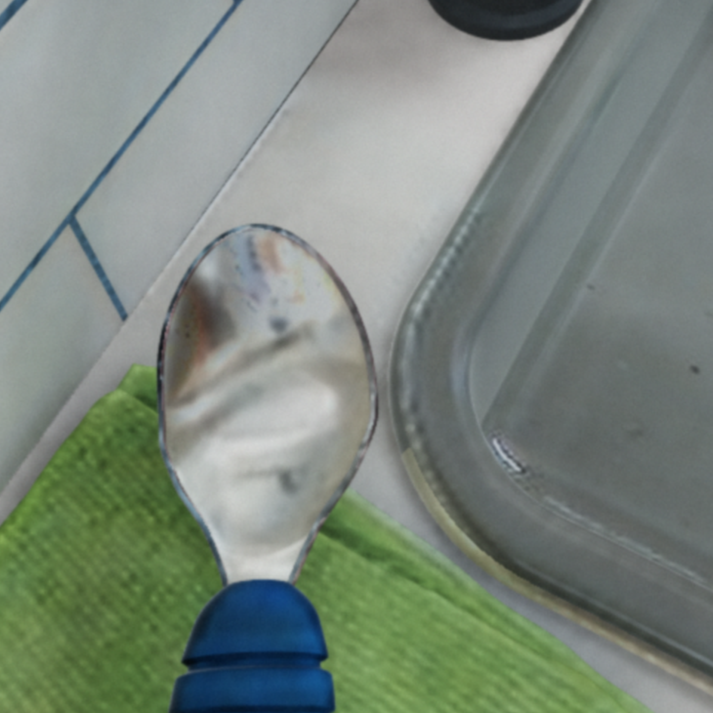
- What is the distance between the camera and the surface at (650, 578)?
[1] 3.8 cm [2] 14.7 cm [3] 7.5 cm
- 2
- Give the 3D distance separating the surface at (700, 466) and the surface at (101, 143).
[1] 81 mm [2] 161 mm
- 2
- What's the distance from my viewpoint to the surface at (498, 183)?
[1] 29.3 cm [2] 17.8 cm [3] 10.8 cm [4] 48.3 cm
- 2
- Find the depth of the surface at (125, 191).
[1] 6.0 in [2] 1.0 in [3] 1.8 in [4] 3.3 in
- 1
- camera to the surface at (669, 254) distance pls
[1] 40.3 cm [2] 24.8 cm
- 2
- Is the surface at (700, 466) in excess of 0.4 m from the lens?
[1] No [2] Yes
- 1
